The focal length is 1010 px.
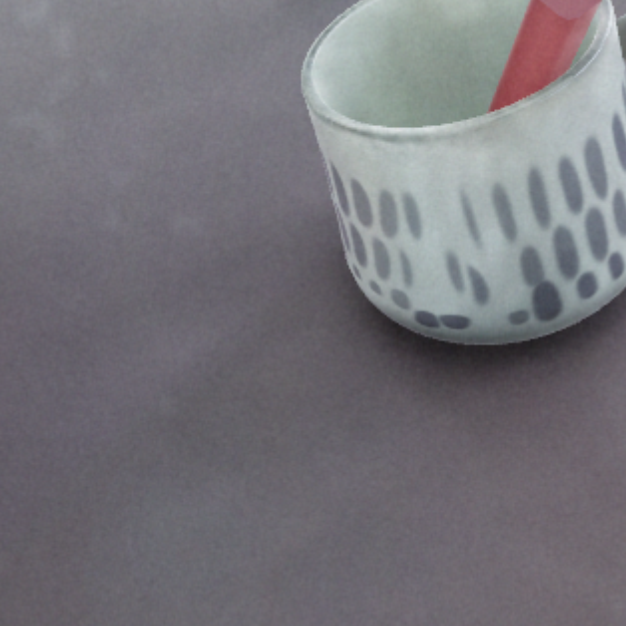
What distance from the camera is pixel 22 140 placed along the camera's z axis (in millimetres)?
527

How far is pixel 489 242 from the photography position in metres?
0.30

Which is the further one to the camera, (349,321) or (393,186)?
(349,321)

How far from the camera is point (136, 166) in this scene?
18.78 inches

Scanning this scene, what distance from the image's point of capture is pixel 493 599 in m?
0.28

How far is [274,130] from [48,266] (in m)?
0.12

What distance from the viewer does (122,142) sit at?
49.6cm

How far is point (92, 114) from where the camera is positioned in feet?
1.72

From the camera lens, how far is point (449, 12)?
1.145 feet

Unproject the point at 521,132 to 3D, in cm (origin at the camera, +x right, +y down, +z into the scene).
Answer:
(5.7, -5.0, 27.5)

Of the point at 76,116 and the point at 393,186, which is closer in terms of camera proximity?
the point at 393,186

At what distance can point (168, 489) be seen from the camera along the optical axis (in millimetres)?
338

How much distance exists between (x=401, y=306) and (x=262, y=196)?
12.2cm

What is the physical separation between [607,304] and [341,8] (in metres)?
0.26

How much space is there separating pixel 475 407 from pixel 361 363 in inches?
1.78

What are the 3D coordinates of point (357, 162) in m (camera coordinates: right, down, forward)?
(0.013, -0.045, 0.298)

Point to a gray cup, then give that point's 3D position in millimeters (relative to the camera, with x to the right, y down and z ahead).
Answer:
[487, 190], at (50, -35, 286)

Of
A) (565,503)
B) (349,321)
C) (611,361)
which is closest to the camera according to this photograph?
(565,503)
